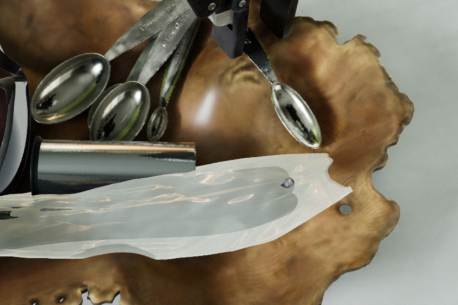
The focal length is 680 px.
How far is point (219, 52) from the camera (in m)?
0.387
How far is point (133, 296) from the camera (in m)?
0.279
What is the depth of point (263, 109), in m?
0.375
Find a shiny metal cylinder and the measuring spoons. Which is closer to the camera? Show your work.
Shiny metal cylinder: at (59, 159), depth ≈ 32.7 cm
Measuring spoons: at (109, 108), depth ≈ 37.4 cm
Comparison: 32.7 < 37.4
Closer to the camera: shiny metal cylinder
